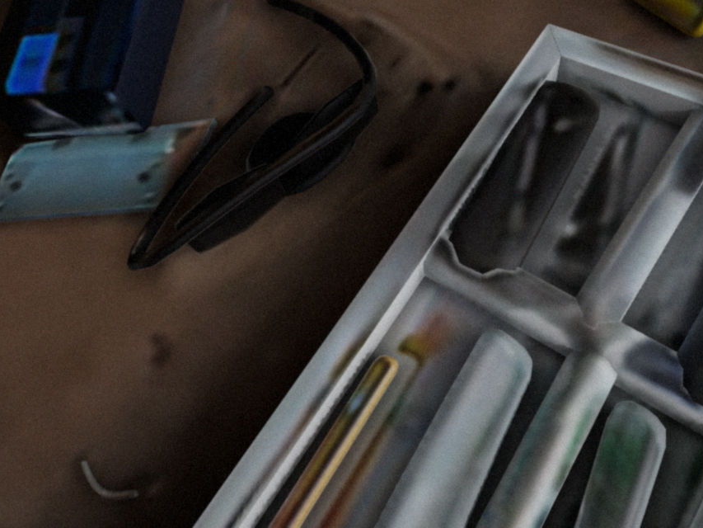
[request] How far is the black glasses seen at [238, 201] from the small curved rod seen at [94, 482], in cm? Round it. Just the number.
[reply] 13
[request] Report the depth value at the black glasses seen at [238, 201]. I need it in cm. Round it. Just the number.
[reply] 26
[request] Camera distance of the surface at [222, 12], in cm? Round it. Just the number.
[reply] 36
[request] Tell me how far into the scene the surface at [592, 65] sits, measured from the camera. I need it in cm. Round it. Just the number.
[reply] 26
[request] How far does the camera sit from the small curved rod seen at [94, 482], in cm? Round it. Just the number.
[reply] 26
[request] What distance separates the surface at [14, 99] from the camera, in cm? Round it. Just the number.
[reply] 31
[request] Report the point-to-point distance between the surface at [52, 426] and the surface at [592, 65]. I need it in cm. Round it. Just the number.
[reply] 28
